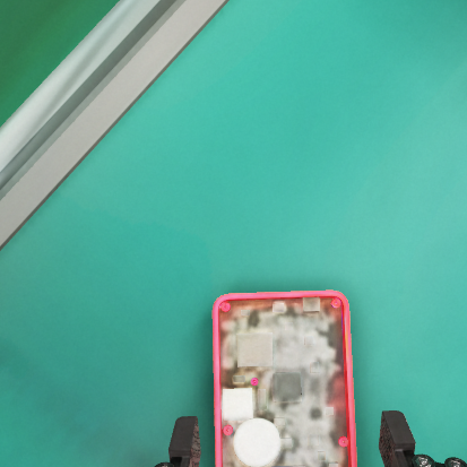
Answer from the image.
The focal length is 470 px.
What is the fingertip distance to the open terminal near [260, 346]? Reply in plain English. Measured from the fingertips, the open terminal near [260, 346] is 5 cm away.
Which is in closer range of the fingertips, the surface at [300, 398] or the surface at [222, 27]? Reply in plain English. Relative to the fingertips, the closer of the surface at [300, 398] and the surface at [222, 27] is the surface at [300, 398].
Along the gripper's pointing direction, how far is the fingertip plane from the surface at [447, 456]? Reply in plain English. The fingertips would come level with the surface at [447, 456] after a forward move of 3 cm.
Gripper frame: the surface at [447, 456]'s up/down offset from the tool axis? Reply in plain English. Aligning the fingers with the surface at [447, 456], as seen in the wrist camera, takes a vertical move of 4 cm down.
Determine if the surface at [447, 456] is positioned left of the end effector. Nope.
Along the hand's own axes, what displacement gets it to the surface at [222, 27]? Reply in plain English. Using the gripper's own axes, the move from the fingertips to the surface at [222, 27] is 3 cm left, 15 cm up and 13 cm forward.
